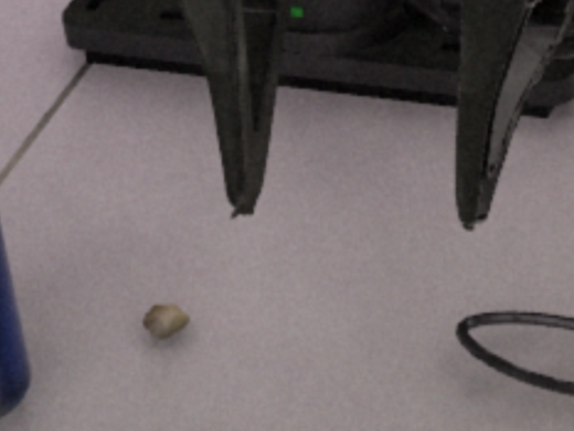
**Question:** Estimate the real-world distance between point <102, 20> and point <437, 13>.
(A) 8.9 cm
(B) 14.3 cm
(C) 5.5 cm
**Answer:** B

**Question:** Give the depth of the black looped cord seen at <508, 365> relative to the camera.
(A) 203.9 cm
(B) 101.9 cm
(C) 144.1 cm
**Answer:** B

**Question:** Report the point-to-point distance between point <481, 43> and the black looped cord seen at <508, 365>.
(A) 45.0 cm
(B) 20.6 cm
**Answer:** B

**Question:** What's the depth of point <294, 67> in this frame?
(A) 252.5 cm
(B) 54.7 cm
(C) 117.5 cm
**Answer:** C

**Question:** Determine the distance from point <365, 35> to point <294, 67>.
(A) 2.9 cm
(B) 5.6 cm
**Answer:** A

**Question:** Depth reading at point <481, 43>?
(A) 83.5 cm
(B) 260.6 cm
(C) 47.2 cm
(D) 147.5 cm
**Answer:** A

